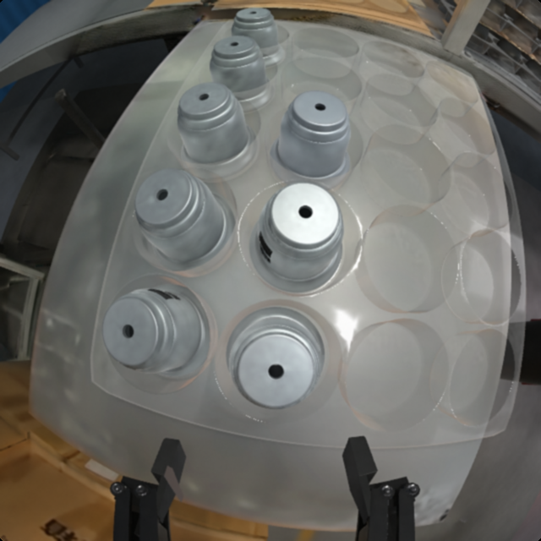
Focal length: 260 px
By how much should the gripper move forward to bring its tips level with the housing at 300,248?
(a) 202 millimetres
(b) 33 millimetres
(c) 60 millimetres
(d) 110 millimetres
d
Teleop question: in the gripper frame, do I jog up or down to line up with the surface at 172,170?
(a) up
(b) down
a
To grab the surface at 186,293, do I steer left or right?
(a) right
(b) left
b
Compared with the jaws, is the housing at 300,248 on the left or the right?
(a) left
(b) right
b
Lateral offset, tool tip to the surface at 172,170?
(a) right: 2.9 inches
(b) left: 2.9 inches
b
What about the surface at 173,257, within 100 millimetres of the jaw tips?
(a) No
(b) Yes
a
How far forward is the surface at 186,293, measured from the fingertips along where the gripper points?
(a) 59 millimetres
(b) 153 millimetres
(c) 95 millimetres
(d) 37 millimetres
b
